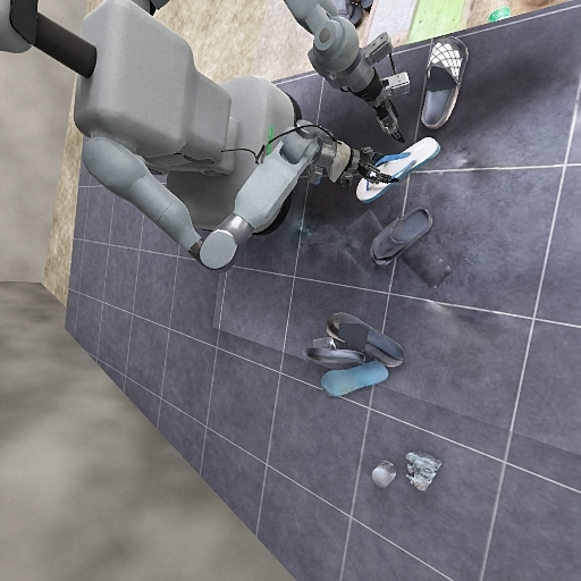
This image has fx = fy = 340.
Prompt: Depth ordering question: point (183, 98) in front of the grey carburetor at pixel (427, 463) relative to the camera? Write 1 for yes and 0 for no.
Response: 1

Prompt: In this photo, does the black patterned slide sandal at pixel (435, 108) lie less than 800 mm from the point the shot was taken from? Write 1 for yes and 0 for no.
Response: 0

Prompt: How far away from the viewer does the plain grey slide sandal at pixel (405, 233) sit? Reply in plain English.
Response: I'd say 1134 mm.

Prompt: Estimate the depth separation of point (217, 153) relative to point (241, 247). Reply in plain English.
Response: That's about 187 mm.

